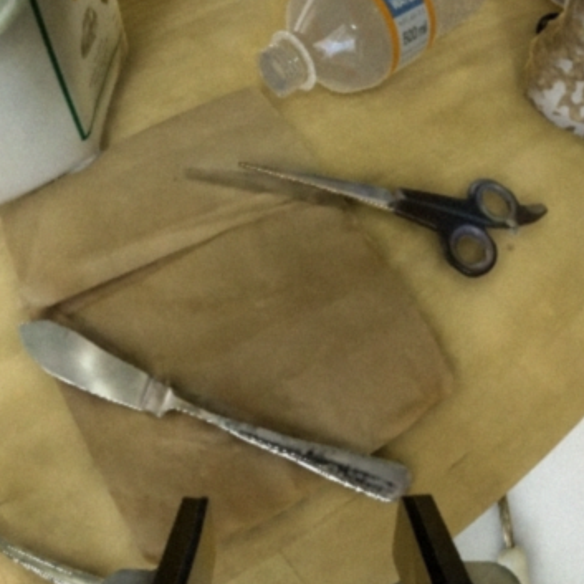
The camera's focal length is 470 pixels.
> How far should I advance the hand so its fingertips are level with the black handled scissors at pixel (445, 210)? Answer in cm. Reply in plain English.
Counting only the direction the gripper points, the black handled scissors at pixel (445, 210) is ahead of the jaw tips by 13.7 centimeters.
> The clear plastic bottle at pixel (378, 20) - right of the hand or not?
Yes
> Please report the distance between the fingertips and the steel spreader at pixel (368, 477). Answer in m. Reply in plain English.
Distance from the claw tips to the steel spreader at pixel (368, 477) is estimated at 0.086 meters.
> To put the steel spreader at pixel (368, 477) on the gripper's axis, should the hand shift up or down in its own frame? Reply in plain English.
For pointing at the steel spreader at pixel (368, 477), the required vertical shift in the gripper's own frame is down.
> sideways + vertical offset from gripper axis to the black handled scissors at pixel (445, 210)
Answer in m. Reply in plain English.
Aligning the claw with the black handled scissors at pixel (445, 210) in the gripper frame takes 0.076 meters right and 0.079 meters up.
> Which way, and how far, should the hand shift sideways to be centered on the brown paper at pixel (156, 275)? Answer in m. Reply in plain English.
To be in line with the brown paper at pixel (156, 275), the fingertips should slide 0.069 meters left.
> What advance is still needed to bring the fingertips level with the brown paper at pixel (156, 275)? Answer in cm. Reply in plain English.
Looking down the gripper's axis, the fingertips are behind the brown paper at pixel (156, 275) by 12.0 centimeters.
